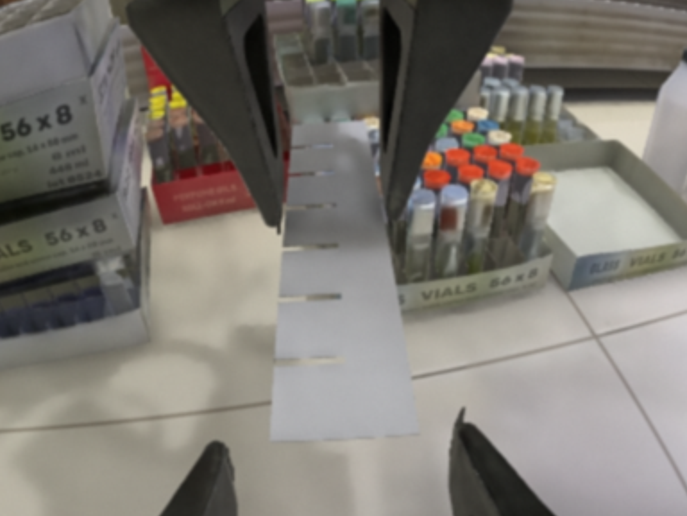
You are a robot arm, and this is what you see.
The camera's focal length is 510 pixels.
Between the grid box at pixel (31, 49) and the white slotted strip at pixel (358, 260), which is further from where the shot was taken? the grid box
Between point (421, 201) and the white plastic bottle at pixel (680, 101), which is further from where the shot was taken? the white plastic bottle at pixel (680, 101)
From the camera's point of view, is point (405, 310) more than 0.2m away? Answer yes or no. yes
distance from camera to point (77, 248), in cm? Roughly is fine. 25cm
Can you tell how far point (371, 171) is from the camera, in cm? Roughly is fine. 17cm
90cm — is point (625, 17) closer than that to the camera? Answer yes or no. yes
